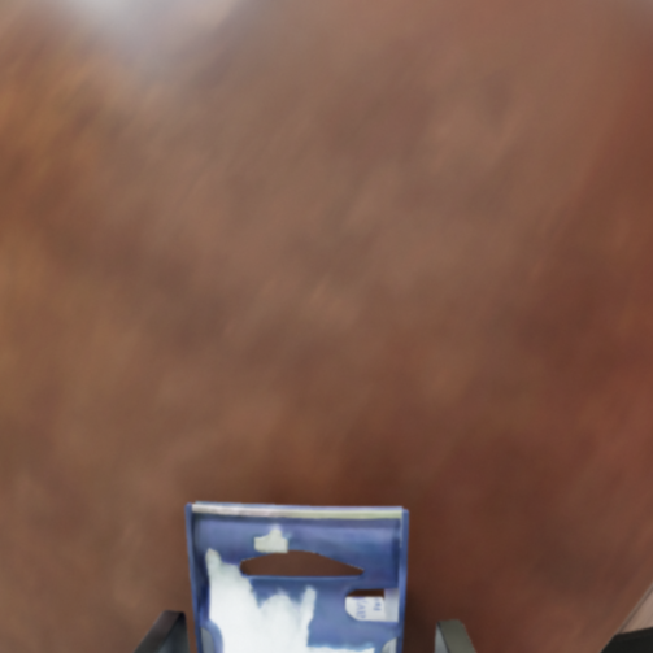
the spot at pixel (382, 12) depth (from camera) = 16 centimeters
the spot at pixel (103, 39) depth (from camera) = 17 centimeters
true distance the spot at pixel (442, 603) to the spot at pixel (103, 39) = 26 centimeters
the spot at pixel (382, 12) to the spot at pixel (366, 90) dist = 4 centimeters
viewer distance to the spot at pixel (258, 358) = 16 centimeters
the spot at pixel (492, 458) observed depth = 16 centimeters
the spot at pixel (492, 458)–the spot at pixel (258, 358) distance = 9 centimeters
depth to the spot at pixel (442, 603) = 15 centimeters
